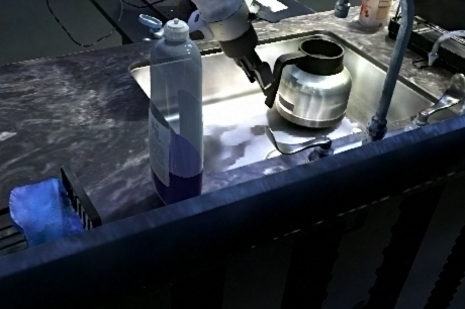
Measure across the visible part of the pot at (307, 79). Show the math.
Real size ≈ 20.4 cm
Opposite edges: (300, 125), (323, 39)
Apparent size = √((323 - 300)² + (125 - 39)²) = 89 px
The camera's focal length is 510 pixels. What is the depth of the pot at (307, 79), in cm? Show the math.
Distance = focal length · real size / apparent size = 510 · 20.4 / 89 = 116.9 cm
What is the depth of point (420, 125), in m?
0.839
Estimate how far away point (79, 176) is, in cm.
75.6
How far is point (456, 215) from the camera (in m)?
0.938
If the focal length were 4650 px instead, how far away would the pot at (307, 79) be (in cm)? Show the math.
Distance = focal length · real size / apparent size = 4650 · 20.4 / 89 = 1065.8 cm
